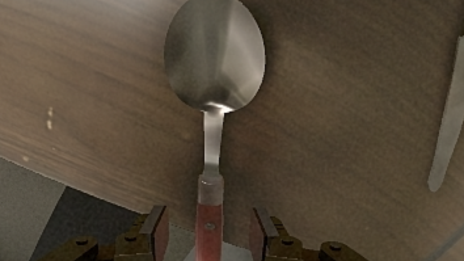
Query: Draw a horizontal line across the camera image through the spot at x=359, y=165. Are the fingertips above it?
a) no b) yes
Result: a)
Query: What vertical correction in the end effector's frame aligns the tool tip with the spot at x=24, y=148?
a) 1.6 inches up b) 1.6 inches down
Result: a)
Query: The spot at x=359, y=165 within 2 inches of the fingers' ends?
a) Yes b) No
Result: b)
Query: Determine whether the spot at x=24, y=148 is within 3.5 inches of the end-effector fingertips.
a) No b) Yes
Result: a)
